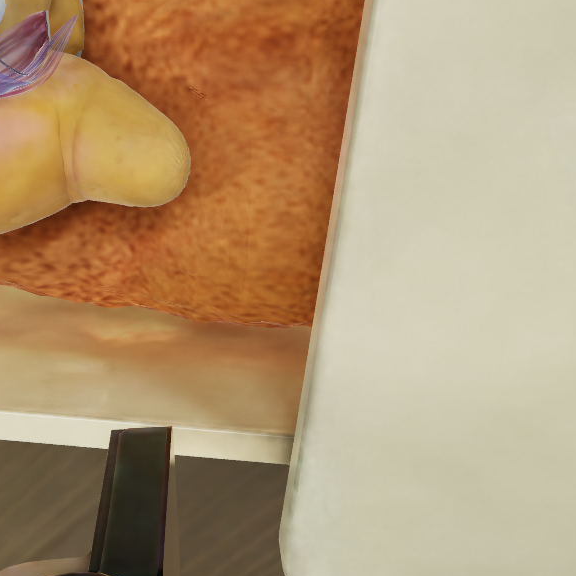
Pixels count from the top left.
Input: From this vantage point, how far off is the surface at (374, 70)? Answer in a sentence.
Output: The camera sees the surface at (374, 70) at a depth of 17.9 cm.
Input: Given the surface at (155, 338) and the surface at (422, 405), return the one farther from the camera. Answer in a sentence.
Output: For the surface at (155, 338) versus the surface at (422, 405), the deeper object is the surface at (155, 338).
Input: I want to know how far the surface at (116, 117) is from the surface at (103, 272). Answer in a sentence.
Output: Going straight from the surface at (116, 117) to the surface at (103, 272) covers 4.2 cm.
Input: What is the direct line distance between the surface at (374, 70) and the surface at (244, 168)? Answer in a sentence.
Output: Going straight from the surface at (374, 70) to the surface at (244, 168) covers 5.3 cm.
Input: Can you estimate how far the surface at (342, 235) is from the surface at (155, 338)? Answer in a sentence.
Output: The segment joining the surface at (155, 338) and the surface at (342, 235) has a length of 7.2 cm.
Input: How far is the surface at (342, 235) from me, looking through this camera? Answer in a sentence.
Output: The distance from the camera to the surface at (342, 235) is 18.5 cm.
